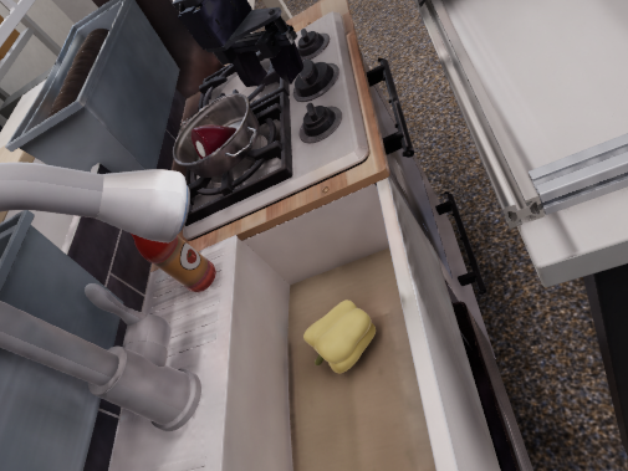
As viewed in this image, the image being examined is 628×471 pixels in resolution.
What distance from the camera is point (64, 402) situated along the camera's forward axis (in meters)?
0.33

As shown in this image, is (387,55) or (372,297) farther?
(387,55)

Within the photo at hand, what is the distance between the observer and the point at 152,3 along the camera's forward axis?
0.62 m

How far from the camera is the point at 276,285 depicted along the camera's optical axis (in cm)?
51.9

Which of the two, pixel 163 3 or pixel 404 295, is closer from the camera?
pixel 404 295

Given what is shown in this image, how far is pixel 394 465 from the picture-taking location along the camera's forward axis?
14.87 inches

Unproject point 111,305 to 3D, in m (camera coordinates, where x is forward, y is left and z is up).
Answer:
(0.359, 0.152, -0.052)

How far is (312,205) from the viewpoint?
0.45m

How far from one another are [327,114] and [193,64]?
1.023 ft

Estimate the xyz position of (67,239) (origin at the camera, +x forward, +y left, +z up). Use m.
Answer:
(0.440, 0.227, -0.003)

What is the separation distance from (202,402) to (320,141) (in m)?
0.26

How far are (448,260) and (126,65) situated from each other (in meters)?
0.50

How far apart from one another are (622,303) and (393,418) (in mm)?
188

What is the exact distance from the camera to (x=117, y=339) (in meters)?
0.44

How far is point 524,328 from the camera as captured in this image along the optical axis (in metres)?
0.82

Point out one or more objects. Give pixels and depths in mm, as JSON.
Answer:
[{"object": "stove knob", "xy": [304, 81], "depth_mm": 526}, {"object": "tap lever", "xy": [154, 331], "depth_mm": 375}, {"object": "silver pot", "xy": [234, 117], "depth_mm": 537}, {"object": "yellow fruit", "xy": [348, 321], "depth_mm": 419}]

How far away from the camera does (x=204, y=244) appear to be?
19.49 inches

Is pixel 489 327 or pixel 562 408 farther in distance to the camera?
pixel 489 327
